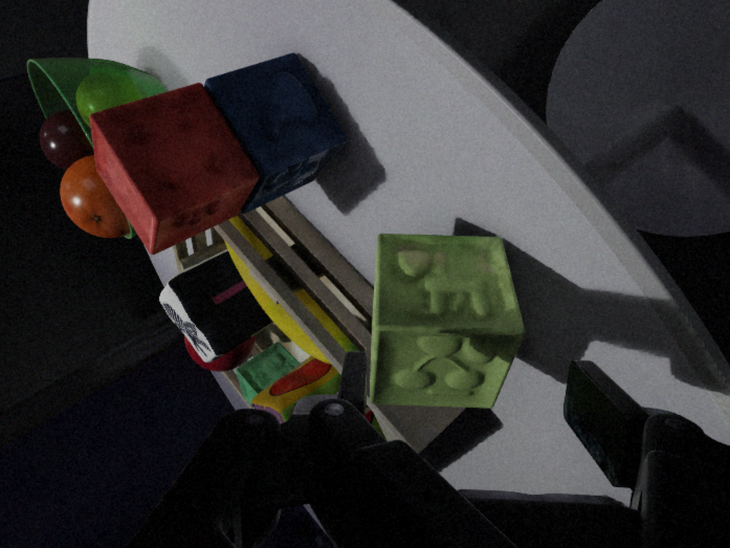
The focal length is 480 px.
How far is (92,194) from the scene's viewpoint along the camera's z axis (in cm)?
38.2

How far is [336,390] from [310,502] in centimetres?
22.0

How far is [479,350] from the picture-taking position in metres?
0.179

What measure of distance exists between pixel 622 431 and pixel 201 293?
33.7 centimetres

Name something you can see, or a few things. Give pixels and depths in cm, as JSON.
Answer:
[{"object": "light green cube", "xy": [435, 350], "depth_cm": 18.0}, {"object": "red cube", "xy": [207, 175], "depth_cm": 21.9}]

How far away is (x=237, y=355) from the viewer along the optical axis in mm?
502

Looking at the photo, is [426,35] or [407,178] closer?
[426,35]

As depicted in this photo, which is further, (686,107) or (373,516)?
(686,107)

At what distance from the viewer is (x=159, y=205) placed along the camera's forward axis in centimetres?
20.6

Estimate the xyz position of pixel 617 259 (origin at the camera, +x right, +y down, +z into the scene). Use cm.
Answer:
(9.0, -0.5, 17.2)

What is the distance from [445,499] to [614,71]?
4.236 ft

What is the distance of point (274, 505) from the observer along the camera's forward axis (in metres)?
0.109

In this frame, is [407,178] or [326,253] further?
[326,253]

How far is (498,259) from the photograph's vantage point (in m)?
0.200

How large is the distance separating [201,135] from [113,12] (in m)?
0.287

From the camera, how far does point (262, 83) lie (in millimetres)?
240

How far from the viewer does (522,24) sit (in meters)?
1.243

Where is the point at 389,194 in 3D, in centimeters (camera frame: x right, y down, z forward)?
(1.3, -4.2, 25.1)
